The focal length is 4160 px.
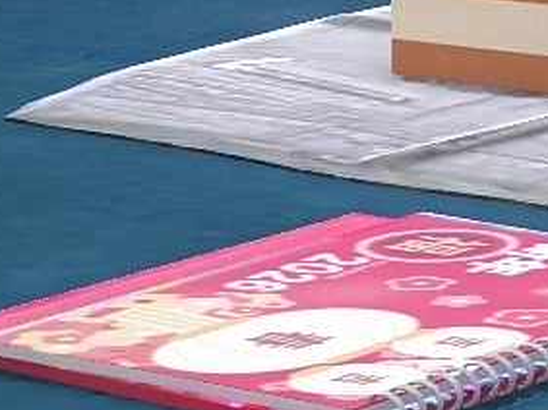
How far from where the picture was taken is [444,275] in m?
1.32

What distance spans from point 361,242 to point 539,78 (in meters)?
0.29

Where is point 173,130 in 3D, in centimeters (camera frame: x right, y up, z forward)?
(-3.8, 2.8, 157.9)

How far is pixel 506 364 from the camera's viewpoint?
47.38 inches

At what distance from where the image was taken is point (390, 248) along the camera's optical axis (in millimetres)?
1357

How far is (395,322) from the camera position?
1.26 m

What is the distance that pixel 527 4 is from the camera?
1.64 m

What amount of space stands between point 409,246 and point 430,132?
21.1cm

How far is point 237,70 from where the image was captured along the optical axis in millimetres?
1694

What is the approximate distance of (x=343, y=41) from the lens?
175.6 centimetres

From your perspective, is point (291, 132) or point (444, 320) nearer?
point (444, 320)

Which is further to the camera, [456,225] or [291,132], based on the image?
[291,132]

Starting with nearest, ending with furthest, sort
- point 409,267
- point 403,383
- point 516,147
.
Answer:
point 403,383 < point 409,267 < point 516,147

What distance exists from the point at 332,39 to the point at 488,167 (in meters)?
0.27

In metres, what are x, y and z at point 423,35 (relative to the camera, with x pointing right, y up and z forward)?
(0.060, 0.068, 1.668)

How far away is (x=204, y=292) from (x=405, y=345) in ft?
0.30

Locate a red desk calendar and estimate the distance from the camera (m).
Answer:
[539, 308], 1.274 m

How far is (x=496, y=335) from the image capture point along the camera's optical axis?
1243 millimetres
